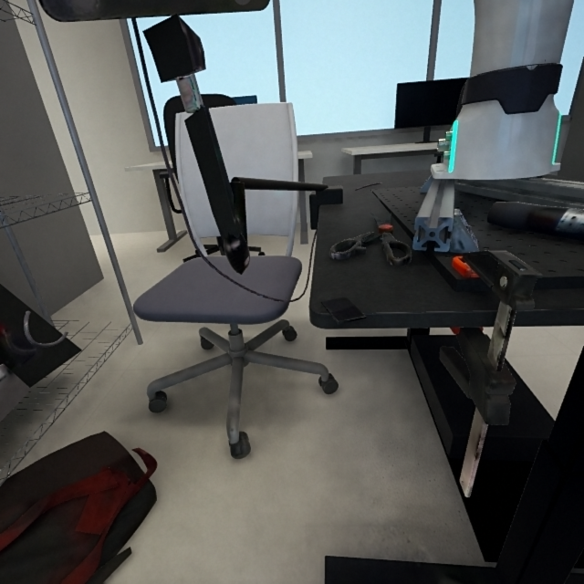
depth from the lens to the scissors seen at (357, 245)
42.1cm

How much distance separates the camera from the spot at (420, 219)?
35.8cm

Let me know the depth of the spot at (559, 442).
45.8cm

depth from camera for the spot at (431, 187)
53.1cm

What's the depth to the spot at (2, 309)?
94.8cm

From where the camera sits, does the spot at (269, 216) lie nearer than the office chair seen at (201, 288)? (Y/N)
N

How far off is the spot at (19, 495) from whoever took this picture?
82.2cm

